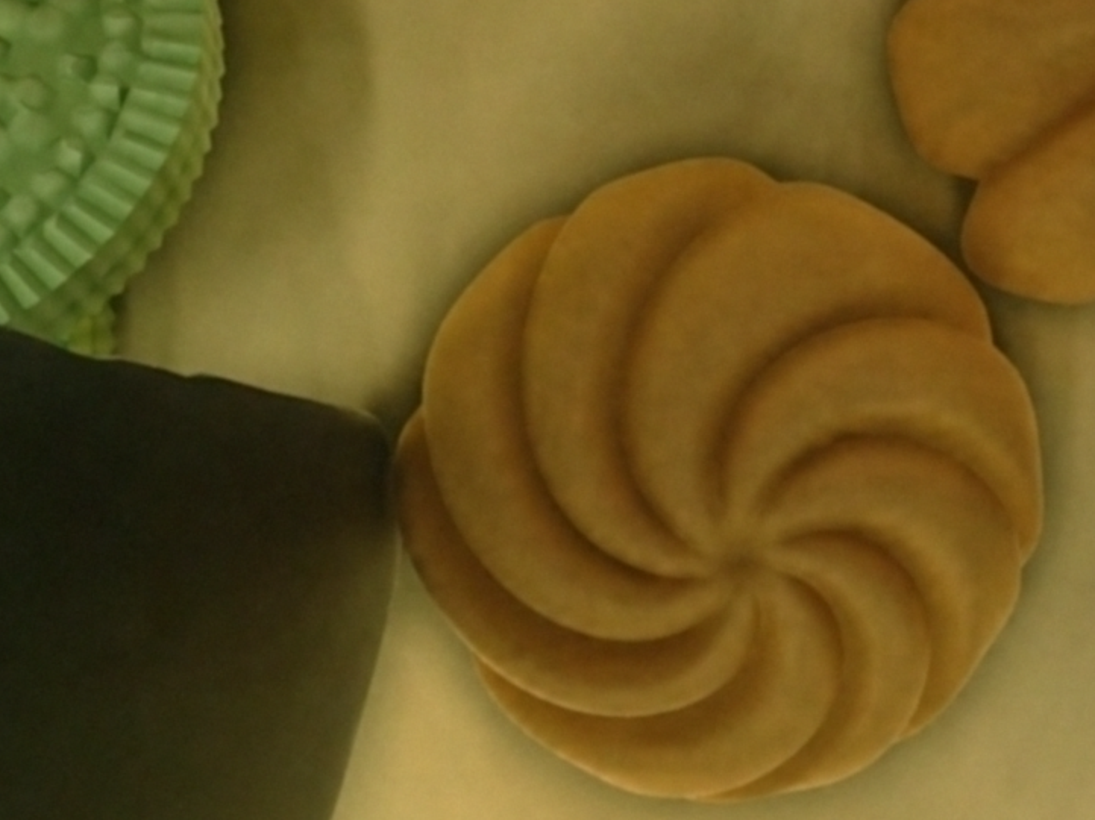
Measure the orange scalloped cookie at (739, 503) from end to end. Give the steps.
Actual size ≈ 3.8 cm
Opposite edges: (563, 216), (888, 746)
Size in pixels = √((888 - 563)² + (746 - 216)²) = 622 px
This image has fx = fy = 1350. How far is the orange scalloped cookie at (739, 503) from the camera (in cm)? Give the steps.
Depth = focal length · actual size / size in pixels = 1350 · 3.8 / 622 = 8.2 cm
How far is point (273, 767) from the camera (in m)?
0.07
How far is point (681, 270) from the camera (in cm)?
8.1
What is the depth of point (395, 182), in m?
0.09
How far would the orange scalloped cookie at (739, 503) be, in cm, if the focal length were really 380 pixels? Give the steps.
Depth = focal length · actual size / size in pixels = 380 · 3.8 / 622 = 2.3 cm
